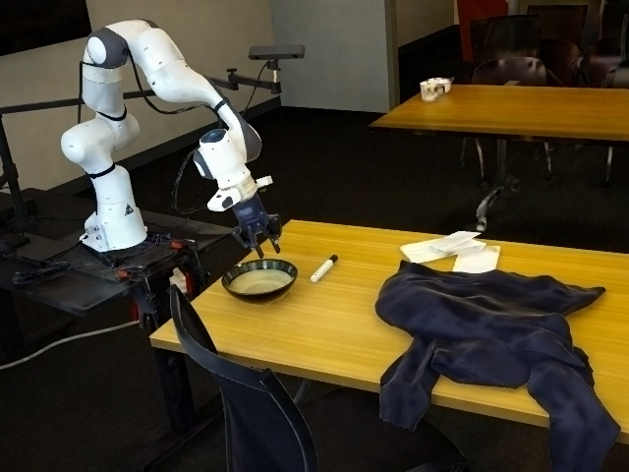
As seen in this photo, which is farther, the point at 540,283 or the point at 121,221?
the point at 121,221

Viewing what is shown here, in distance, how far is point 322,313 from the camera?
182.6 cm

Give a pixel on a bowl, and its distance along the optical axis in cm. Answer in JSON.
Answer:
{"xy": [241, 280], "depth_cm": 197.1}

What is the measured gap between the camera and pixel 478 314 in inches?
63.40

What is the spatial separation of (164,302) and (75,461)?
712 millimetres

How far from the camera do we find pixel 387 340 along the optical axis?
168.2cm

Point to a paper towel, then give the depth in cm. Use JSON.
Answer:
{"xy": [449, 245], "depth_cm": 204.3}

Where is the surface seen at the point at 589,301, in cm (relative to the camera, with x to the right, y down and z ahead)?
(64.9, 15.4, 172.1)

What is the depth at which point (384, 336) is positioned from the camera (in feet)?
5.57

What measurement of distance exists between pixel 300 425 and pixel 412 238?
0.99 metres

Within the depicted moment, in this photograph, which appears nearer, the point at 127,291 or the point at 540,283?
the point at 540,283

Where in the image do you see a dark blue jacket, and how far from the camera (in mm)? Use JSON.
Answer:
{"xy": [445, 331], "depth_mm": 1597}

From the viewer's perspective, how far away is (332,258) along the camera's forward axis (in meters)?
2.07

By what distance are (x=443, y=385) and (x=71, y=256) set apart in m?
1.33

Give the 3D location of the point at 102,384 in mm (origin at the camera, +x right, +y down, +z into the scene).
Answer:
(-853, 599, 2934)

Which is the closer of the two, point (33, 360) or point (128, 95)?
point (128, 95)

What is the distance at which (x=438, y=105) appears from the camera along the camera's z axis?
3564 mm

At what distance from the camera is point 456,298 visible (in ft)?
5.53

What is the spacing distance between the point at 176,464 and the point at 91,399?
0.58 metres

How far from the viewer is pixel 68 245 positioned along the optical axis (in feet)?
7.78

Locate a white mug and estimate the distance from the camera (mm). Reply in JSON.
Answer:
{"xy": [427, 95], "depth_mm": 3623}
